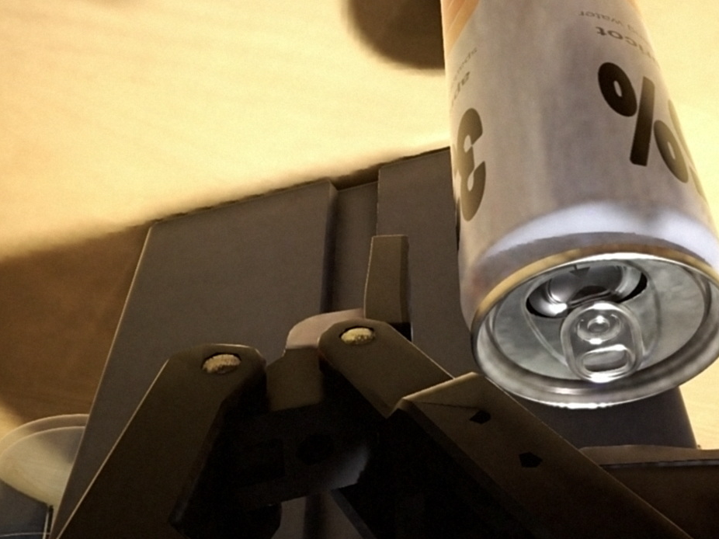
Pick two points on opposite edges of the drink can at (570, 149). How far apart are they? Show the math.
Physical size ≈ 5.3 cm
Edges: (452, 179), (680, 123)
Size in pixels = √((680 − 452)² + (179 − 123)²) = 235 px
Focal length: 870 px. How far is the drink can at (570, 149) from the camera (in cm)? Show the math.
Depth = focal length × physical size / size in pixels = 870 × 5.3 / 235 = 19.6 cm
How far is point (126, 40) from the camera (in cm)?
29.9
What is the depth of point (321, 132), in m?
0.329
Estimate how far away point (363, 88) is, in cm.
31.4
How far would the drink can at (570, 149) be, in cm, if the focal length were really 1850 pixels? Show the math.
Depth = focal length × physical size / size in pixels = 1850 × 5.3 / 235 = 41.7 cm
